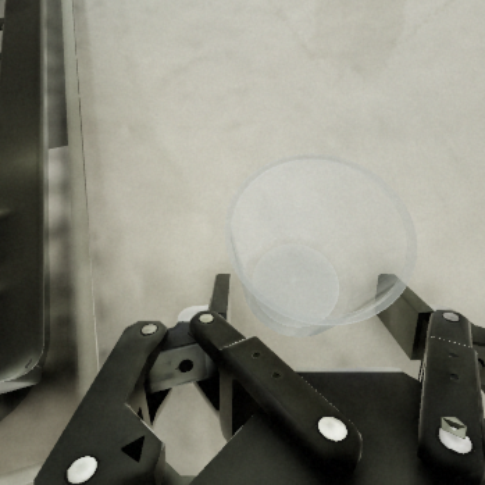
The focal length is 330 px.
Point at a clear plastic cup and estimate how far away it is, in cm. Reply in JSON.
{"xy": [300, 285], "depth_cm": 17.7}
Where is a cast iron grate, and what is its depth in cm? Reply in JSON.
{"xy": [15, 335], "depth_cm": 12.2}
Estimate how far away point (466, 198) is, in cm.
20.2
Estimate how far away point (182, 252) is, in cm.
18.7
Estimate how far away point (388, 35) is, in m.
0.272
